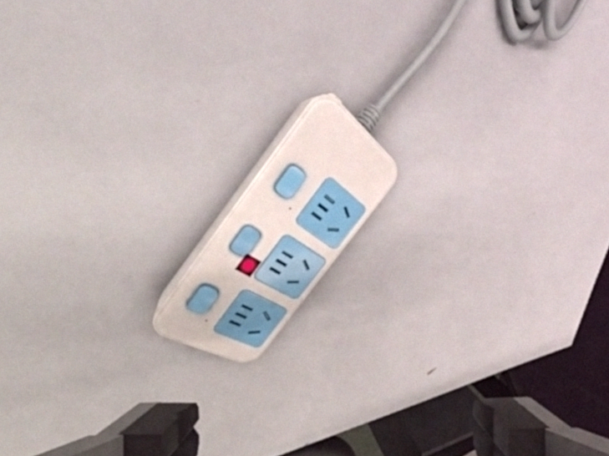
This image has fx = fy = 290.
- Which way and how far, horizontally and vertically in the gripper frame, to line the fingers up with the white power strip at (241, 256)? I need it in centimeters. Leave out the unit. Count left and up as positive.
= (+5.6, +4.7)
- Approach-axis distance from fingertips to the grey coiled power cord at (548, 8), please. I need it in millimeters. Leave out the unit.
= 106
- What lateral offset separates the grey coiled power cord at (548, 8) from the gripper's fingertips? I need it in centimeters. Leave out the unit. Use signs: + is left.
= -14.0
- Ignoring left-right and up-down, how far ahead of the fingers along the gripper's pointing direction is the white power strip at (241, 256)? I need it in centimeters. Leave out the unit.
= 8.6
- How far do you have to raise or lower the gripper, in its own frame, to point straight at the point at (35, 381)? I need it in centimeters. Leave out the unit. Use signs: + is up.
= -3.0
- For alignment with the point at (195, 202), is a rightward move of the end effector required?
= no
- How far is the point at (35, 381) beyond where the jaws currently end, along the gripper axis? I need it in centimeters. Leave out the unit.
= 10.0
